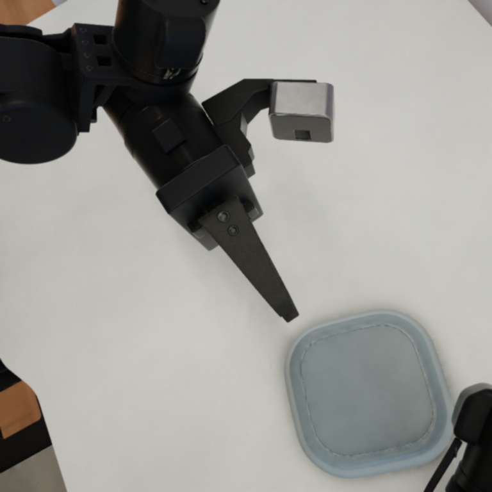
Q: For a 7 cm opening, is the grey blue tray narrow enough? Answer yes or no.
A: no
